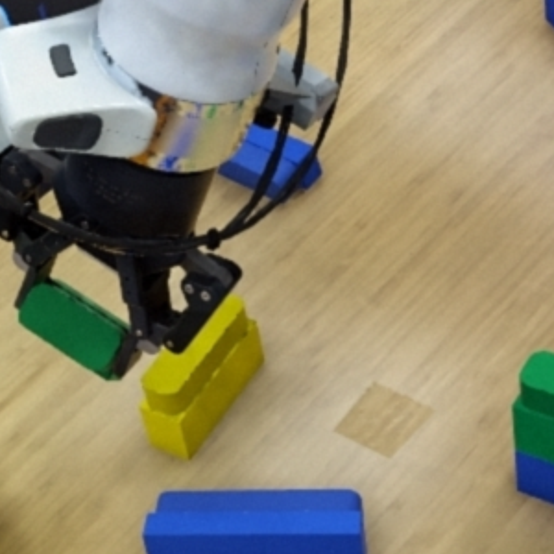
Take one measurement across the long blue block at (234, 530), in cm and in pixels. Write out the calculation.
Physical span ≈ 12.8 cm
Endpoints: (144, 530), (363, 530)
Span in the image = 363 - 144 = 219 px
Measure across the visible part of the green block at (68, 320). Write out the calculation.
Physical span ≈ 6.1 cm
Endpoints: (28, 293), (118, 353)
Span in the image = √((118 - 28)² + (353 - 293)²) = 108 px
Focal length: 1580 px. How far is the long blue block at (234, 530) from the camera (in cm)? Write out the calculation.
Distance from the camera = focal length · physical span / span in the image = 1580 · 12.8 / 219 = 92.3 cm
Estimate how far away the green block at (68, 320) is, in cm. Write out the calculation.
Distance from the camera = focal length · physical span / span in the image = 1580 · 6.1 / 108 = 89.2 cm
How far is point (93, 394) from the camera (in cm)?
107.5
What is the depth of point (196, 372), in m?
0.99
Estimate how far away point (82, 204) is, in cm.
80.2
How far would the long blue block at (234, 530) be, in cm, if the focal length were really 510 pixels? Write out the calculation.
Distance from the camera = focal length · physical span / span in the image = 510 · 12.8 / 219 = 29.8 cm
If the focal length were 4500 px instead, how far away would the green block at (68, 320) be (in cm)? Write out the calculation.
Distance from the camera = focal length · physical span / span in the image = 4500 · 6.1 / 108 = 254.2 cm
